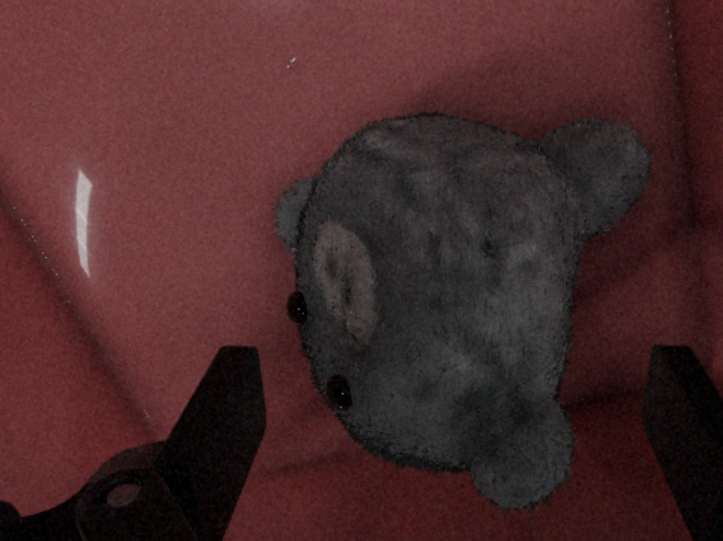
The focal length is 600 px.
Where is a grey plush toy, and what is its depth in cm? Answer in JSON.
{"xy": [401, 236], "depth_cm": 13.1}
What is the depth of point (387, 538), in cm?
20.7
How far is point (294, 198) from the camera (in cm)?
18.6
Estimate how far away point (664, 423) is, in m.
0.122
